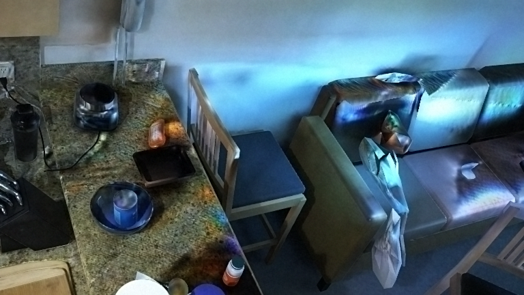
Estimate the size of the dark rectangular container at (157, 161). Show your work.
Real size ≈ 18.6 cm
Edges: (138, 170), (189, 159)
Apparent size = √((189 − 138)² + (170 − 159)²) = 52 px
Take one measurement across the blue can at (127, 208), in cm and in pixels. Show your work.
Real size ≈ 6.8 cm
Edges: (114, 208), (137, 208)
Apparent size = 137 − 114 = 23 px
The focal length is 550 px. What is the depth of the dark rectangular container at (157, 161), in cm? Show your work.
Distance = focal length × real size ÷ apparent size = 550 × 18.6 ÷ 52 = 196.7 cm
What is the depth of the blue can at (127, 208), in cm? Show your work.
Distance = focal length × real size ÷ apparent size = 550 × 6.8 ÷ 23 = 162.6 cm
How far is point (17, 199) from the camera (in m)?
1.56
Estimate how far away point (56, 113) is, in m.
1.97
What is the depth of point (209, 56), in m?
2.28
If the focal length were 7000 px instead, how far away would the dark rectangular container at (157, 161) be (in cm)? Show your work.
Distance = focal length × real size ÷ apparent size = 7000 × 18.6 ÷ 52 = 2503.8 cm
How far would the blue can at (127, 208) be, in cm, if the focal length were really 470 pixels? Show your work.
Distance = focal length × real size ÷ apparent size = 470 × 6.8 ÷ 23 = 139.0 cm
